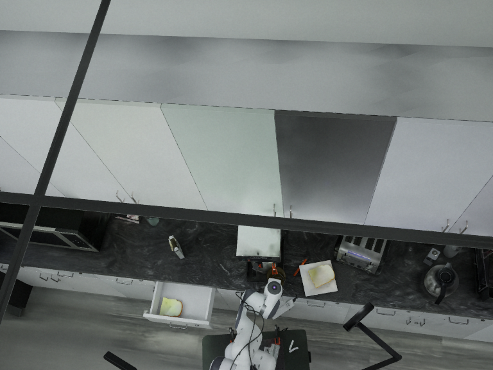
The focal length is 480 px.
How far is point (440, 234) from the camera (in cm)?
74.4
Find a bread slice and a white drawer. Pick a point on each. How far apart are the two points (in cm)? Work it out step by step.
Bread slice: at (316, 275), depth ≈ 275.8 cm
White drawer: at (195, 296), depth ≈ 299.2 cm
Difference in the image plane ≈ 73.6 cm
Depth difference = 299.2 - 275.8 = 23.4 cm
Total distance = √(difference in the image plane² + depth difference²) = √(73.6² + 23.4²) = 77.2 cm
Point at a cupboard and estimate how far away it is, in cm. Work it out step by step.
Position in the image: (316, 164)
Edges: (279, 165), (380, 170)
Size in the image = √((380 - 279)² + (170 - 165)²) = 101 px
Real size ≈ 39.5 cm
Distance from the camera = focal length × real size / size in the image = 480 × 39.5 / 101 = 187.7 cm
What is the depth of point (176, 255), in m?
2.929
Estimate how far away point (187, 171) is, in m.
2.126
